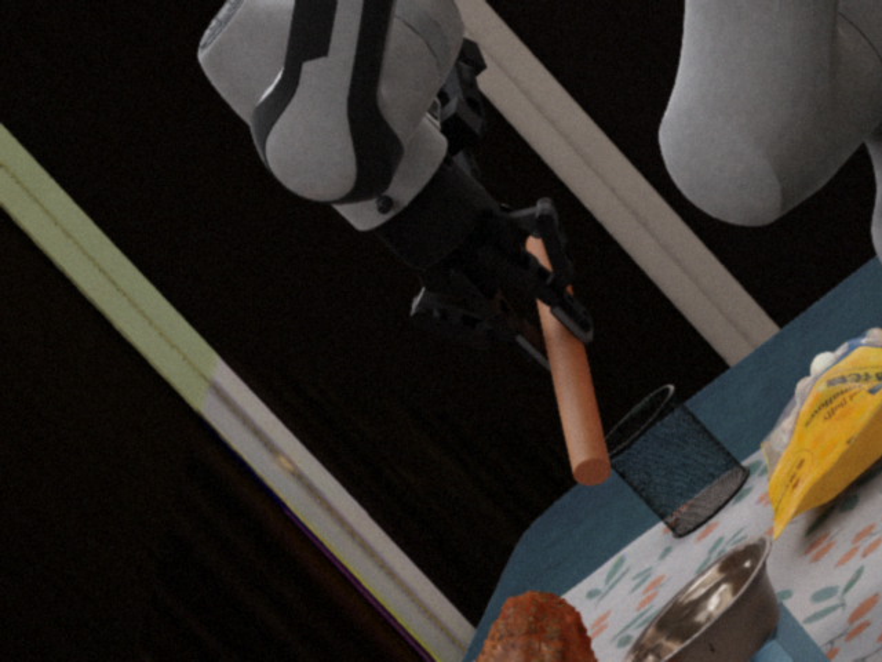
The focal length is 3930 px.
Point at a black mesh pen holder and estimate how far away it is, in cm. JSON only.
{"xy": [720, 495], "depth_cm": 326.5}
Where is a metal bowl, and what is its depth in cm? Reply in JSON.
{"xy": [718, 615], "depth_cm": 251.7}
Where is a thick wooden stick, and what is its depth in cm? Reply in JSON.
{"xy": [582, 430], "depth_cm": 268.2}
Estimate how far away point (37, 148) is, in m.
3.65
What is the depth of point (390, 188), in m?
2.66
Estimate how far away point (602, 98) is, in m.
4.09
